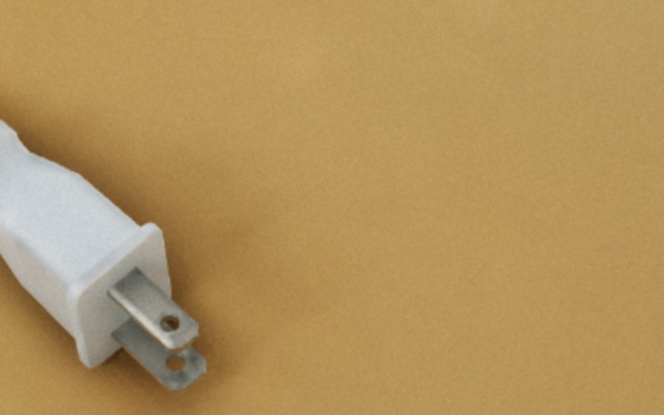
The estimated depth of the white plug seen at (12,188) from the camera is 47.9cm.
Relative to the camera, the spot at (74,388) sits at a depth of 48.5cm.
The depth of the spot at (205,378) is 48.7cm.
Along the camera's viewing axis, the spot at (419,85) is 51.3cm out.
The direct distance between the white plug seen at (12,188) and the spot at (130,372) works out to 3.7cm.
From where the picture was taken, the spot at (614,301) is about 49.6cm away.
